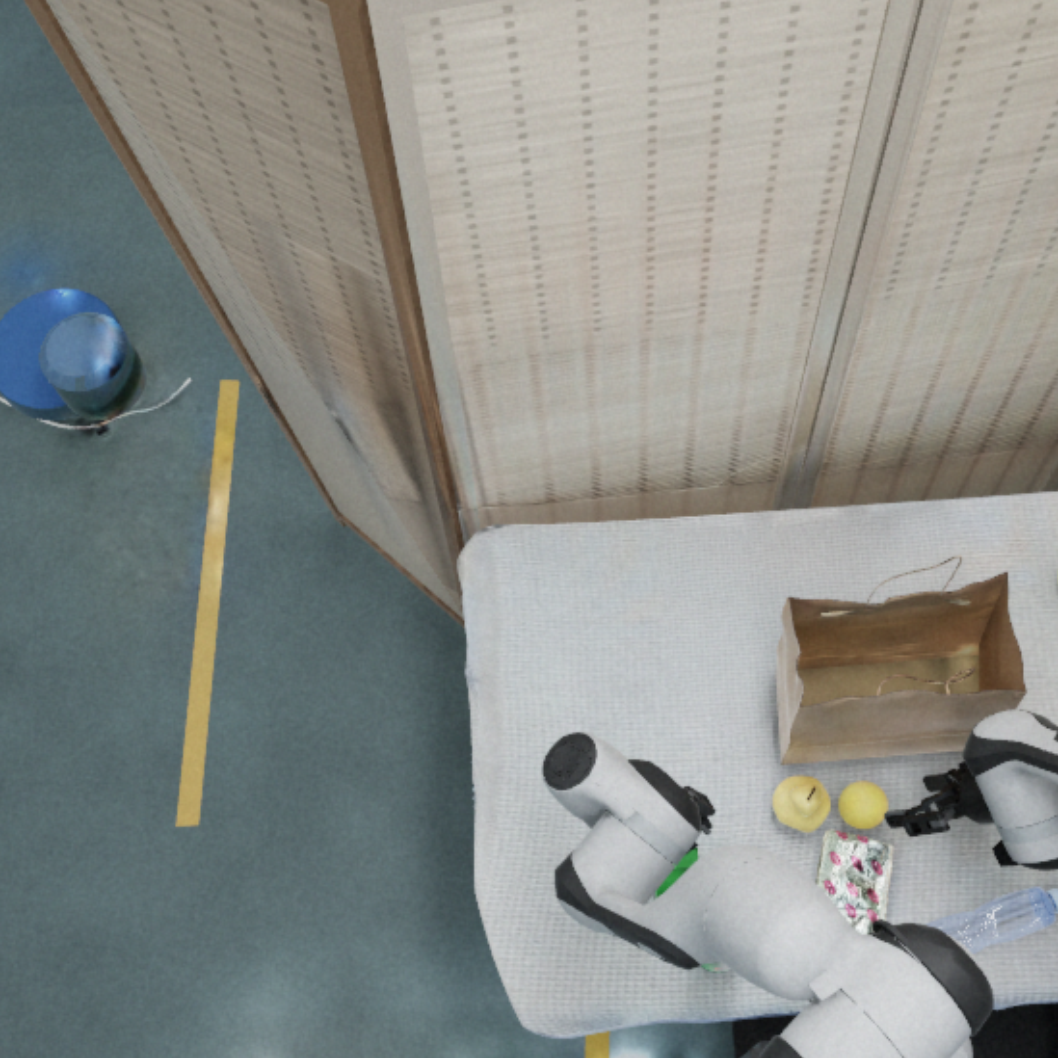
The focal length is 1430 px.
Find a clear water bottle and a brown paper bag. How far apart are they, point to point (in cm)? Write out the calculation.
Clear water bottle: pixel (981, 925), depth ≈ 184.9 cm
Brown paper bag: pixel (856, 700), depth ≈ 173.7 cm
Offset across the image ≈ 34.9 cm
Depth offset = 184.9 - 173.7 = 11.2 cm
Total distance = sqrt(offset across the image^2 + depth offset^2) = sqrt(34.9^2 + 11.2^2) = 36.7 cm
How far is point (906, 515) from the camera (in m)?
2.09
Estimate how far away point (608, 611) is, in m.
2.09
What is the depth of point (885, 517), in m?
2.10
